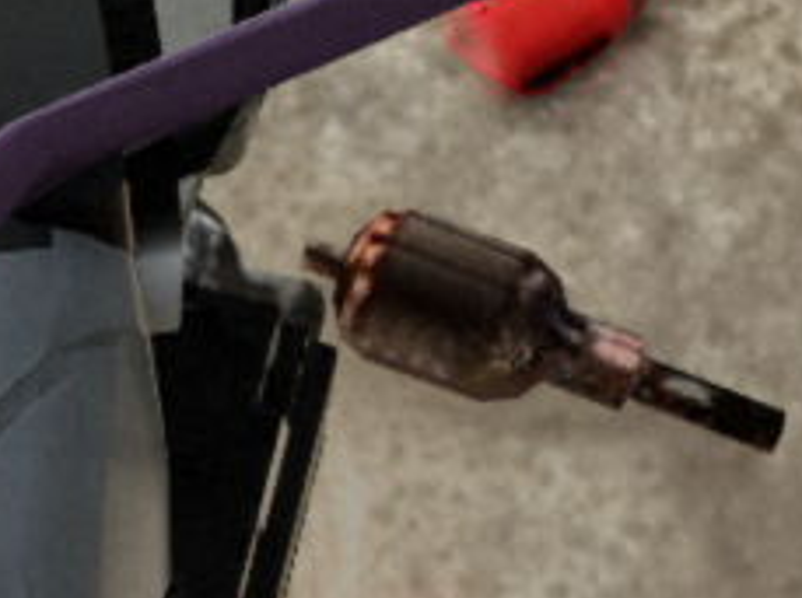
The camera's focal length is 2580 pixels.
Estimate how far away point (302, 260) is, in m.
0.558
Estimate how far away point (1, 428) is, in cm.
21.9
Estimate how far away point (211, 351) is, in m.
0.433
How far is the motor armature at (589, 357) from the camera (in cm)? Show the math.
Physical size ≈ 11.0 cm
Edge pixels: (305, 252), (784, 429)
Apparent size = √((784 − 305)² + (429 − 252)²) = 511 px
Distance from the camera = focal length × physical size / apparent size = 2580 × 11.0 / 511 = 55.5 cm
